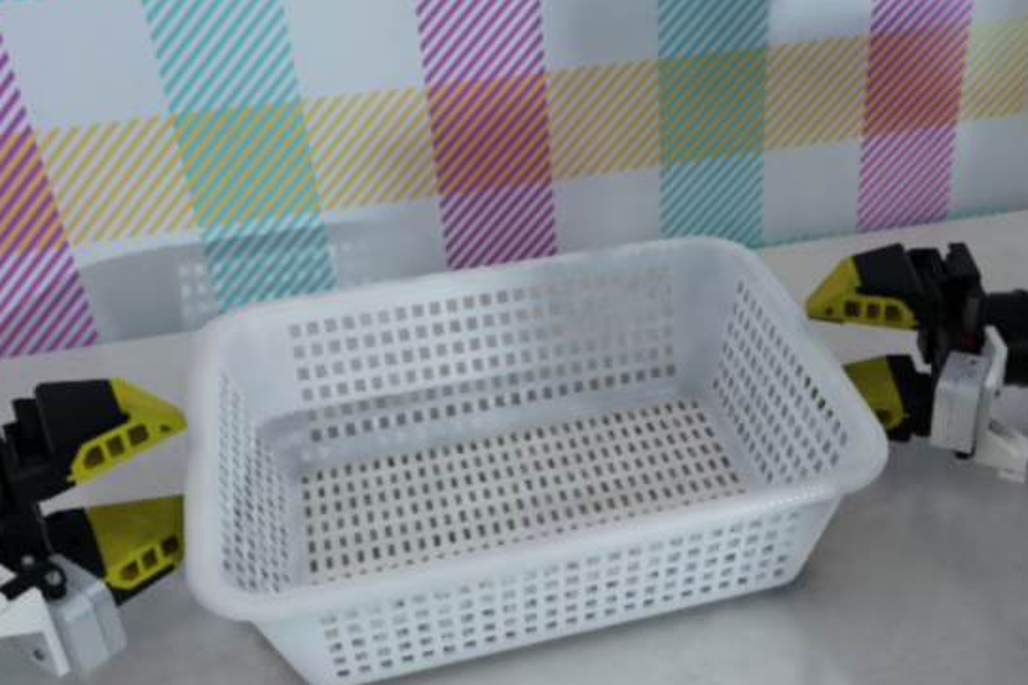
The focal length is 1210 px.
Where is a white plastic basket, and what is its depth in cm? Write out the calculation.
Pixel: (545, 562)
Opposite edges: (184, 513), (866, 405)
Apparent size = √((866 − 184)² + (513 − 405)²) = 690 px
Real size ≈ 35.3 cm
Depth = focal length × real size ÷ apparent size = 1210 × 35.3 ÷ 690 = 61.9 cm
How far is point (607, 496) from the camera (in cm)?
75.0
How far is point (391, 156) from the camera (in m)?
0.898
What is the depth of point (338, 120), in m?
0.872
